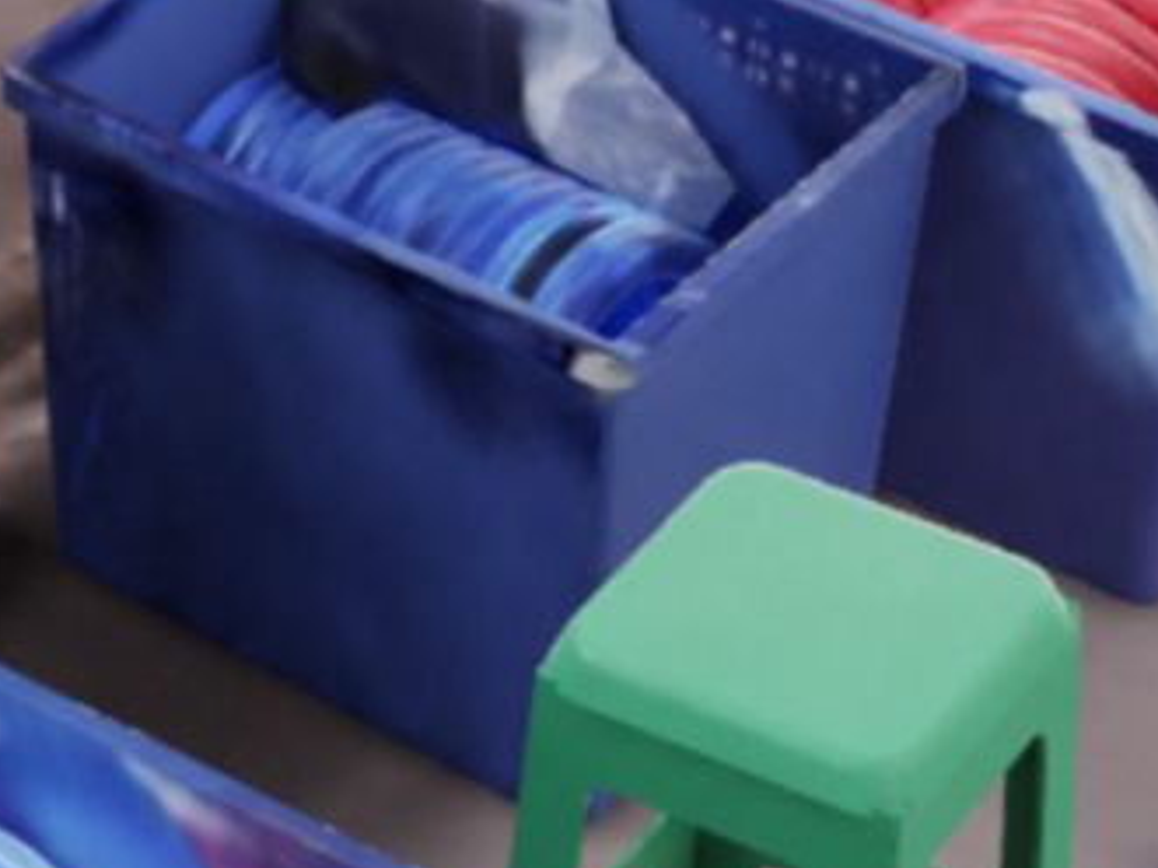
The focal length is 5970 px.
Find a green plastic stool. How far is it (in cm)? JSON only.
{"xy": [743, 666], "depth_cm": 369.2}
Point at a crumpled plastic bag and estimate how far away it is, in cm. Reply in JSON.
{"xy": [446, 19], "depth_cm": 449.8}
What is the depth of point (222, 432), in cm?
433.2
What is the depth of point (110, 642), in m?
4.459
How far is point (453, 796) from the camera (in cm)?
430.9
